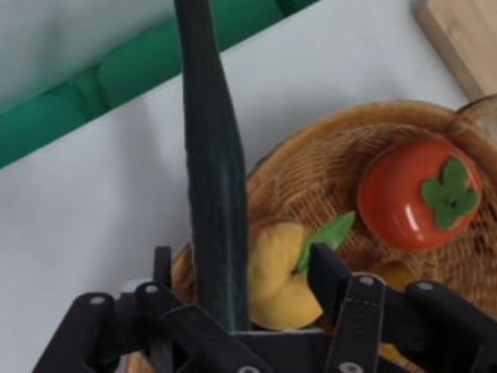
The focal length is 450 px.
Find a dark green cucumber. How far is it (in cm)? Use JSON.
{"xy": [194, 20], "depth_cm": 23.9}
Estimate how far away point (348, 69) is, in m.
0.407
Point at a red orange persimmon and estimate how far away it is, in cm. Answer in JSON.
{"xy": [401, 207], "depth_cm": 32.9}
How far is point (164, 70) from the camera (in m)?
0.579
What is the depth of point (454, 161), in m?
0.326
